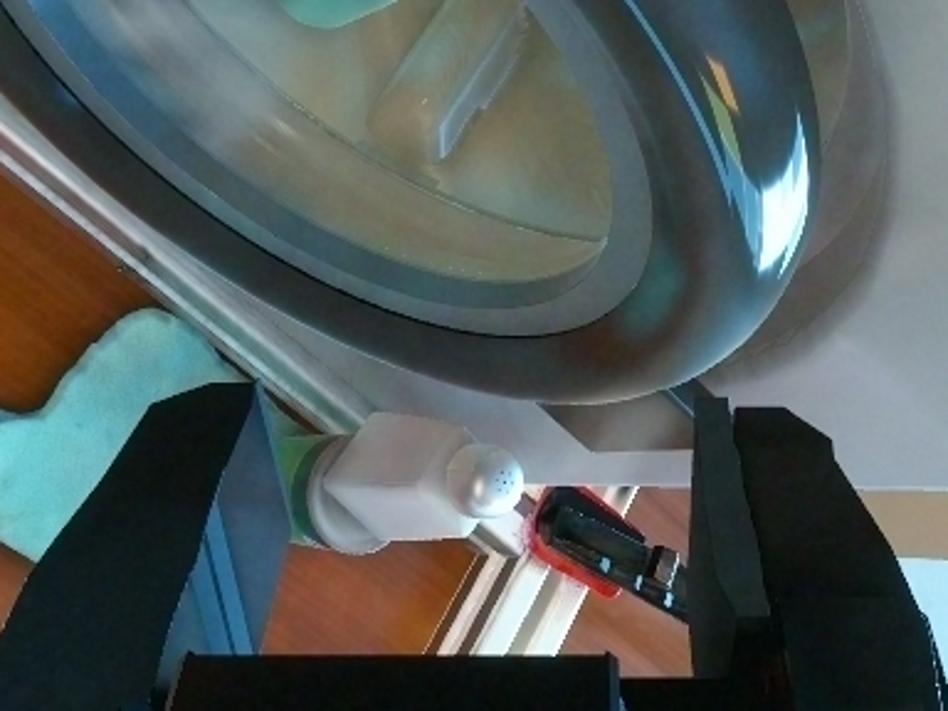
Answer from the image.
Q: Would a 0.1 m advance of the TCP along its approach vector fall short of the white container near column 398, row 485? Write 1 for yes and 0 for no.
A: 1
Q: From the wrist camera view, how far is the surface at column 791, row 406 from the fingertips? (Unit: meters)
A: about 0.204 m
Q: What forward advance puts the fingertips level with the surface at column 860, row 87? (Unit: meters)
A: about 0.139 m
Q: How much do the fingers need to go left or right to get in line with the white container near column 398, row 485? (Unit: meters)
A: left: 0.045 m
